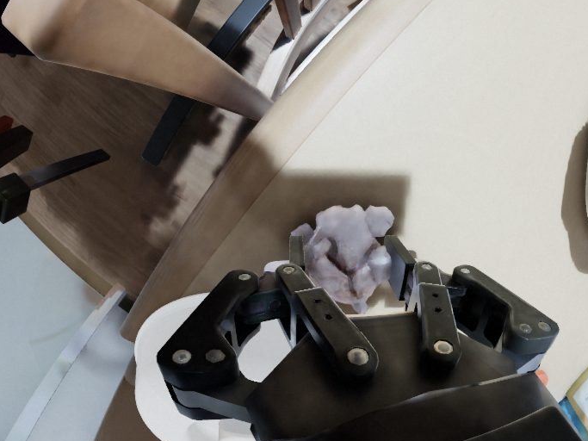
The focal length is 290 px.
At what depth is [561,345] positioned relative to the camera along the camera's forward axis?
25.2cm

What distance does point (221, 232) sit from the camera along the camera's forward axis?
172 mm

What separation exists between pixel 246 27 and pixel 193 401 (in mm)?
869

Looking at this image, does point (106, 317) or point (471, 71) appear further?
point (106, 317)

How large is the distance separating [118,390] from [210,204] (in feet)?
2.928

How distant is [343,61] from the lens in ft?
0.459

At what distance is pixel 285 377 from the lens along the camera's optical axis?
0.233 ft

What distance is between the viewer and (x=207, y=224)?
172mm

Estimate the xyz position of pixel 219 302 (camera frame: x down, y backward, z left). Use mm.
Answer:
(29, -98, 27)

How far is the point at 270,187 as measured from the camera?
16.3cm

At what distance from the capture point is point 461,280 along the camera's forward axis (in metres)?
0.114

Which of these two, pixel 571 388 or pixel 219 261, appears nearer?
pixel 219 261

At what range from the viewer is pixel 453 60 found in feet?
0.451

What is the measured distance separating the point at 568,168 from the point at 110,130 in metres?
1.157

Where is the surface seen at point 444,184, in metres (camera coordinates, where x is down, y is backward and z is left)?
(-0.022, -0.166, -0.095)

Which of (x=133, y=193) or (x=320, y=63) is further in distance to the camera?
(x=133, y=193)

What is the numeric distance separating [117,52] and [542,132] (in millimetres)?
258

